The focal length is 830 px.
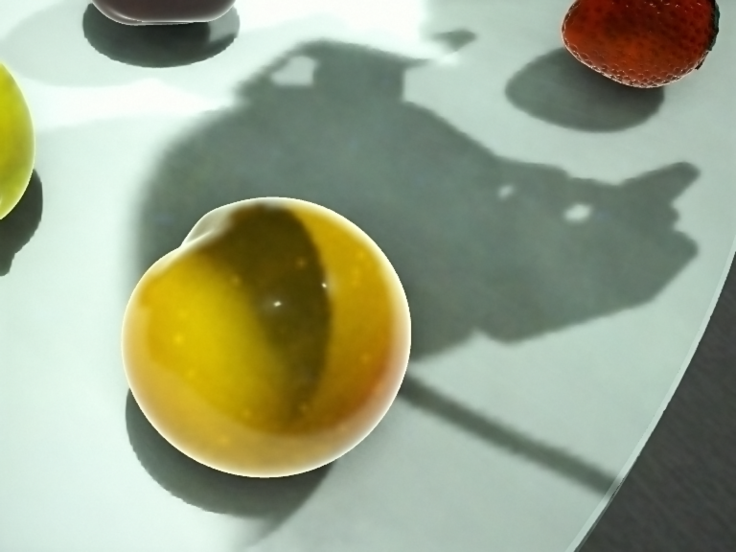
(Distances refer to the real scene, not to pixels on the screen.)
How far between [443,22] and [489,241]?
108mm

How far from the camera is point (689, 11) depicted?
0.26m

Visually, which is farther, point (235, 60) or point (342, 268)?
point (235, 60)

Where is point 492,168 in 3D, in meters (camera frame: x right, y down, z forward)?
(0.039, -0.034, 0.258)

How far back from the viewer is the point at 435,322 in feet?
0.71

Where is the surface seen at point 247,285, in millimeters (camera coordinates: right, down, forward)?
(-22, 2, 150)

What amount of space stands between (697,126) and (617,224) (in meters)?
0.06

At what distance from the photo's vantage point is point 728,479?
1037 mm

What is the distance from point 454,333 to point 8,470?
0.11 meters

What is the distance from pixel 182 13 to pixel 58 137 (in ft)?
0.18

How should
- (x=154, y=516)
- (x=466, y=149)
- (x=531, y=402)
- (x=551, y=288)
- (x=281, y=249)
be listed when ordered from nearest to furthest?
(x=281, y=249) < (x=154, y=516) < (x=531, y=402) < (x=551, y=288) < (x=466, y=149)

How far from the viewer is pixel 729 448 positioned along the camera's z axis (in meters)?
1.07

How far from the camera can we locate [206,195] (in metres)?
0.24

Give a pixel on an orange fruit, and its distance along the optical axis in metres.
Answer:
(218, 360), 0.148 metres

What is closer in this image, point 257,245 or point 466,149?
point 257,245

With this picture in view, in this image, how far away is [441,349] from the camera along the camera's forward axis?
213mm

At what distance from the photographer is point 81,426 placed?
191 millimetres

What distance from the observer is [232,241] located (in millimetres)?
157
